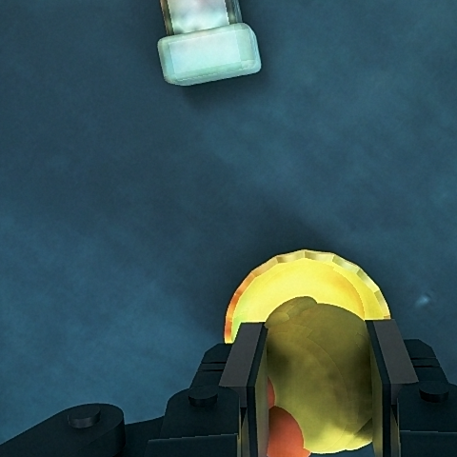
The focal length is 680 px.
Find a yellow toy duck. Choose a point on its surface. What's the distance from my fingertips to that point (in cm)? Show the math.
Where the fingertips would meet: at (318, 372), depth ≈ 15.2 cm
Yellow toy duck: at (335, 364), depth ≈ 13.8 cm
Ahead = object depth - fingertip depth = 13.8 - 15.2 = -1.4 cm
Right of the fingertips ≈ 0.3 cm
Down from the fingertips ≈ -0.5 cm
Distance = sqrt(ahead^2 + right^2 + down^2) = sqrt((-1.4)^2 + 0.3^2 + (-0.5)^2) = 1.5 cm
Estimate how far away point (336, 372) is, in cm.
13.8
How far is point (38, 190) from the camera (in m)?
0.197
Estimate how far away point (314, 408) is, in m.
0.139
